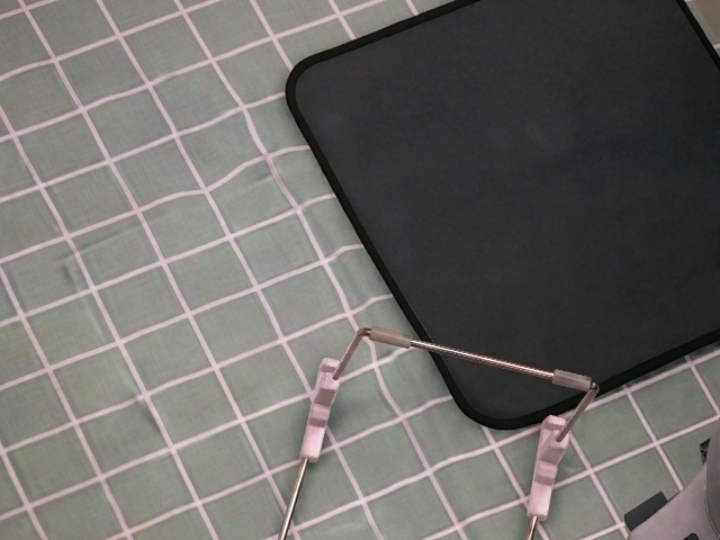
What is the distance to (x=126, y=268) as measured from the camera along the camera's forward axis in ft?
5.982

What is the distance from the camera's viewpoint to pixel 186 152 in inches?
73.46

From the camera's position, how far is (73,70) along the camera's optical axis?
1.879 metres

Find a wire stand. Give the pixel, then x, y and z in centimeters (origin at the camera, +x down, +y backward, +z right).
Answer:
[318, 420], at (9.2, -177.8, -2.5)

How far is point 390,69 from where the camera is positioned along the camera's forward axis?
75.15 inches

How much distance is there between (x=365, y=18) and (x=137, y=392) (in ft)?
1.027

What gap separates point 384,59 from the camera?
6.271 feet

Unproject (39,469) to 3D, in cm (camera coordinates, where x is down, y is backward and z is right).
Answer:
(12.1, -175.7, -19.4)

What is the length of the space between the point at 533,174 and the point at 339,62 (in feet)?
0.485

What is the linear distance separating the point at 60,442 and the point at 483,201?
0.321 m

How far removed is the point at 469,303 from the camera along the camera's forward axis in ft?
6.046

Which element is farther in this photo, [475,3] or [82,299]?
[475,3]

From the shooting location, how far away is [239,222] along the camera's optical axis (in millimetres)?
1850

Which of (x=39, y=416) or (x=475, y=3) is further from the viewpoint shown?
(x=475, y=3)

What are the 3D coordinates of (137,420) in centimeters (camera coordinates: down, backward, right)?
(9.2, -178.0, -13.6)

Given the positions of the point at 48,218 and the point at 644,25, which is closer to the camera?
the point at 48,218

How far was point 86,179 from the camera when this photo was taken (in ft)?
6.057

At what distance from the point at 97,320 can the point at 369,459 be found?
19.0 cm
